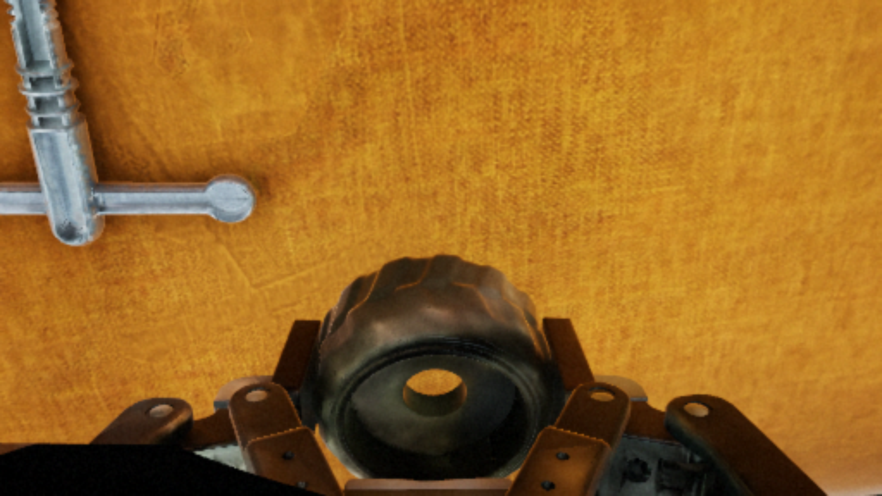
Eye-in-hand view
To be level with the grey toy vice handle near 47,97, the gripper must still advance 0.049 metres.
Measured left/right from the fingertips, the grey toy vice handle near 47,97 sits 0.117 metres to the left.
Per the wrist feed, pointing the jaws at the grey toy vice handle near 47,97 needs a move up.
